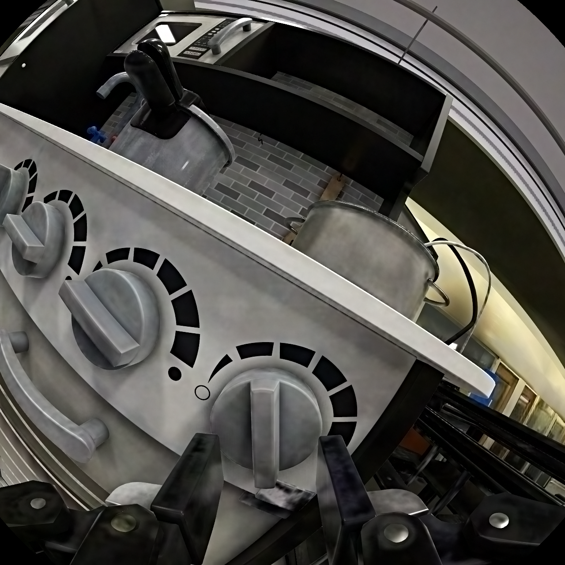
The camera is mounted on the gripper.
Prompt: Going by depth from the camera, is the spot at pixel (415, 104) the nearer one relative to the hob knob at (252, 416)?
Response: Nope

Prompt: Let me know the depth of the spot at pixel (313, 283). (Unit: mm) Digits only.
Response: 76

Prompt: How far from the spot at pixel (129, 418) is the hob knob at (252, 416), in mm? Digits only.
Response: 68

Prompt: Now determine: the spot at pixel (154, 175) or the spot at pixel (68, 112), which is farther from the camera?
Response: spot at pixel (68, 112)

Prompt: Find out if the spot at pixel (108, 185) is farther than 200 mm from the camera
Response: Nope

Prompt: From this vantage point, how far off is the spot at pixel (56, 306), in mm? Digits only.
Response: 91

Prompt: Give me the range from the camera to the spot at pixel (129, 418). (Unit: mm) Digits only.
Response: 88

